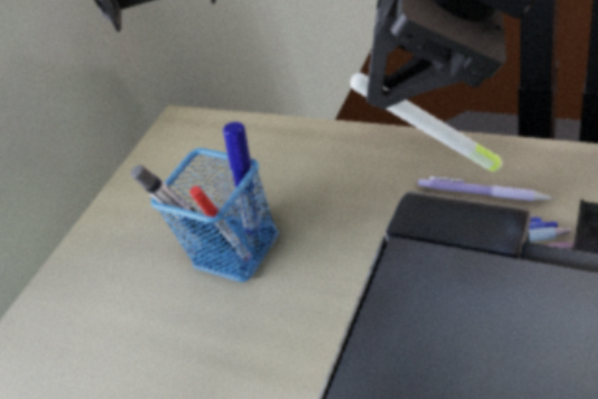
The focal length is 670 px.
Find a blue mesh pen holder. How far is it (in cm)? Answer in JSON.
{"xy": [268, 233], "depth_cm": 67.2}
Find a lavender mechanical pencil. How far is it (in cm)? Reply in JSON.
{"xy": [446, 186], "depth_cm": 67.4}
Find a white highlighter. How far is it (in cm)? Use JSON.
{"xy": [427, 120], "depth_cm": 46.0}
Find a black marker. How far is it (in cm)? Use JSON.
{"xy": [164, 194], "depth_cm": 58.2}
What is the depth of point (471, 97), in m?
1.936
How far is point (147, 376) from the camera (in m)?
0.579
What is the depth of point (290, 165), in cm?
74.4
